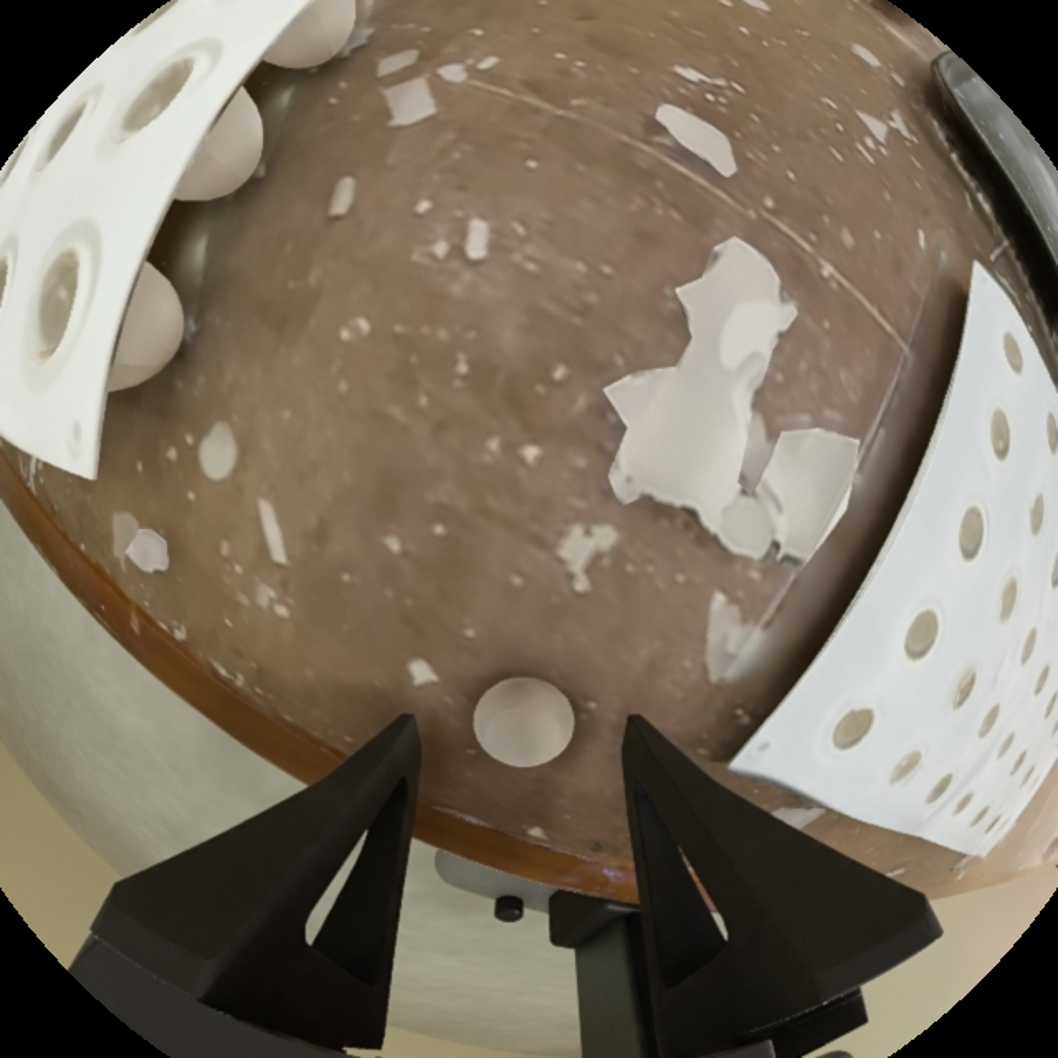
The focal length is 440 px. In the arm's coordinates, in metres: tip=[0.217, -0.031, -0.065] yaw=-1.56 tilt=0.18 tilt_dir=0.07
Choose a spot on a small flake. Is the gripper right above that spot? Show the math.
Small flake: at (700, 142)
Where the gripper would land: (522, 701)
Offset right in the image ≈ 0.048 m
Offset up in the image ≈ 0.155 m
Image right, in the arm's axes = (cos(yaw), sin(yaw)) = (cos(-1.56), sin(-1.56)) = (0.011, -1.000)
Image up, in the arm's axes = (-sin(yaw), cos(yaw)) = (1.000, 0.011)
Move = offset right × image right + offset up × image up = 0.048 × (0.011, -1.000) + 0.155 × (1.000, 0.011) = (0.156, -0.046) m
New position = tip + move = (0.217, -0.031) + (0.156, -0.046) = (0.373, -0.077) m
Distance to move = √(0.156² + (-0.046)²) = 0.163 m
Lined up (within 0.02 m)? 0.163 ≥ 0.02, so no
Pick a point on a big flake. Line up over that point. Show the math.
Big flake: at (667, 407)
Where the gripper would land: (522, 701)
Offset right in the image ≈ 0.033 m
Offset up in the image ≈ 0.076 m
Image right, in the arm's axes = (cos(yaw), sin(yaw)) = (cos(-1.56), sin(-1.56)) = (0.011, -1.000)
Image up, in the arm's axes = (-sin(yaw), cos(yaw)) = (1.000, 0.011)
Move = offset right × image right + offset up × image up = 0.033 × (0.011, -1.000) + 0.076 × (1.000, 0.011) = (0.076, -0.032) m
New position = tip + move = (0.217, -0.031) + (0.076, -0.032) = (0.293, -0.063) m
Distance to move = √(0.076² + (-0.032)²) = 0.082 m
Lined up already (within 0.02 m)? 0.082 ≥ 0.02, so no
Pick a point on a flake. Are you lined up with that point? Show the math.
Flake: at (151, 561)
Where the gripper would land: (522, 701)
Offset right in the image ≈ -0.120 m
Offset up in the image ≈ 0.035 m
Image right, in the arm's axes = (cos(yaw), sin(yaw)) = (cos(-1.56), sin(-1.56)) = (0.011, -1.000)
Image up, in the arm's axes = (-sin(yaw), cos(yaw)) = (1.000, 0.011)
Move = offset right × image right + offset up × image up = -0.120 × (0.011, -1.000) + 0.035 × (1.000, 0.011) = (0.034, 0.120) m
New position = tip + move = (0.217, -0.031) + (0.034, 0.120) = (0.251, 0.089) m
Distance to move = √(0.034² + 0.120²) = 0.125 m
Lined up (within 0.02 m)? 0.125 ≥ 0.02, so no
